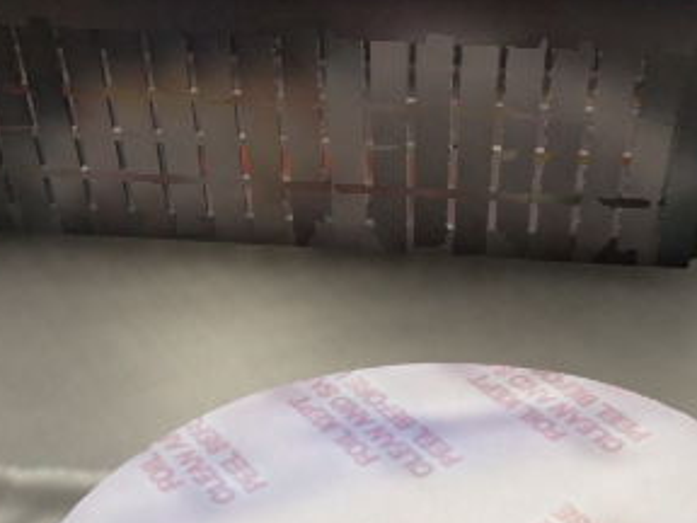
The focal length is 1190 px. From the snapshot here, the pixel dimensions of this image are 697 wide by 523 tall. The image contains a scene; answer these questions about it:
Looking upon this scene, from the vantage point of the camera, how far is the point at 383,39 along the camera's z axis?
0.248 m

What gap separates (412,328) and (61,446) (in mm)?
78

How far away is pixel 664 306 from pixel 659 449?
0.562 ft

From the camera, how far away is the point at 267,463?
0.098 meters

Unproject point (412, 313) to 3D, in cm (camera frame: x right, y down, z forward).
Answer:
(1.4, 1.1, 26.1)

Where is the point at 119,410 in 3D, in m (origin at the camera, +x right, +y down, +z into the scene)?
(-0.045, 0.029, 0.234)

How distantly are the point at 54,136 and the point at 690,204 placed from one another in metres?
0.143

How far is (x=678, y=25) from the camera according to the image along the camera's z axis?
0.779ft

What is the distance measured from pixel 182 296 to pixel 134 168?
3.3 centimetres

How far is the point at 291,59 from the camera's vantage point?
0.253 metres

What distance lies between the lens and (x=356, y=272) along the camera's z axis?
275 mm

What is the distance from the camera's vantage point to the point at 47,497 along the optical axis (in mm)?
213

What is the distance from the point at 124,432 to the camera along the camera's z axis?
228 mm

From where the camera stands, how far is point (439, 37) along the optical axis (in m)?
0.246
